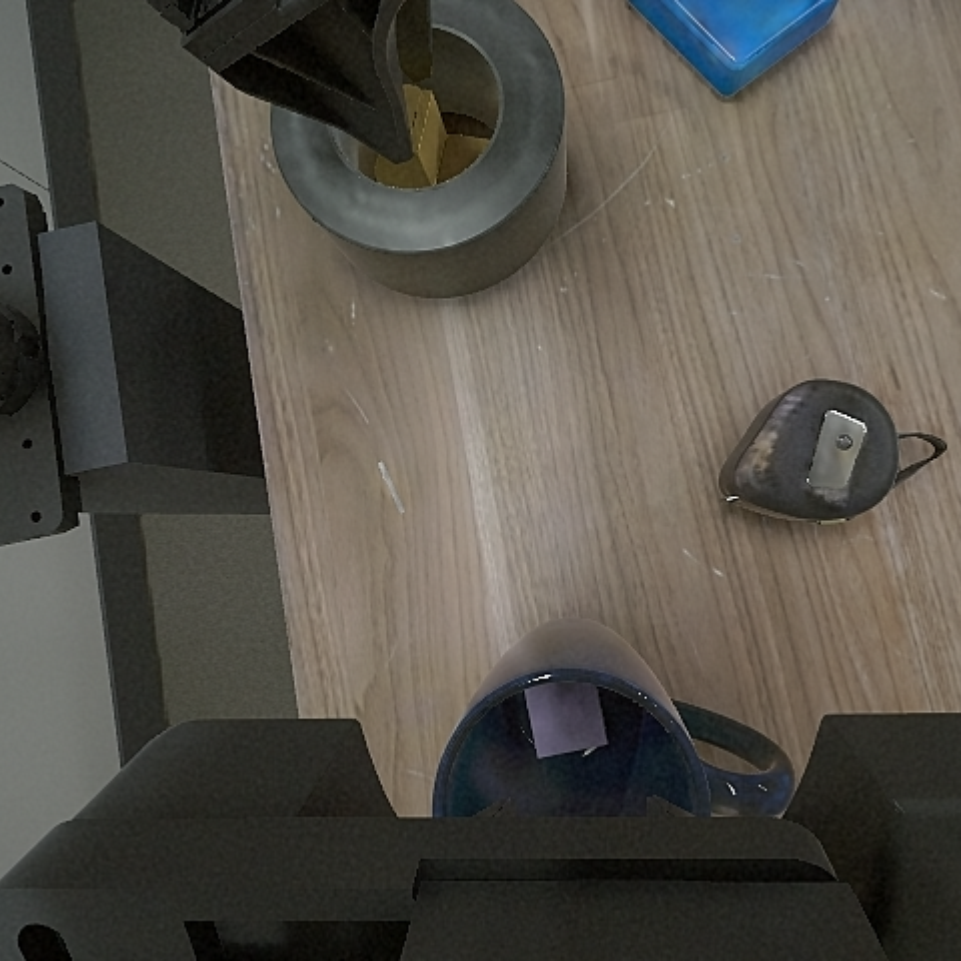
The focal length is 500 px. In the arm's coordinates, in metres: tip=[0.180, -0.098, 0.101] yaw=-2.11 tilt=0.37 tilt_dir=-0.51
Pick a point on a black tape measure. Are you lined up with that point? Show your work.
Black tape measure: at (797, 473)
Going straight down, the gripper lands at: (579, 700)
Offset right in the image ≈ 0.097 m
Offset up in the image ≈ 0.099 m
Image right, in the arm's axes = (cos(yaw), sin(yaw)) = (cos(-2.11), sin(-2.11)) = (-0.513, -0.858)
Image up, in the arm's axes = (-sin(yaw), cos(yaw)) = (0.858, -0.513)
Move = offset right × image right + offset up × image up = 0.097 × (-0.513, -0.858) + 0.099 × (0.858, -0.513) = (0.035, -0.134) m
Goal = tip + move = (0.180, -0.098) + (0.035, -0.134) = (0.215, -0.232) m
Length of the move = √(0.035² + (-0.134)²) = 0.138 m
Lined up (within 0.02 m)? 0.138 ≥ 0.02, so no
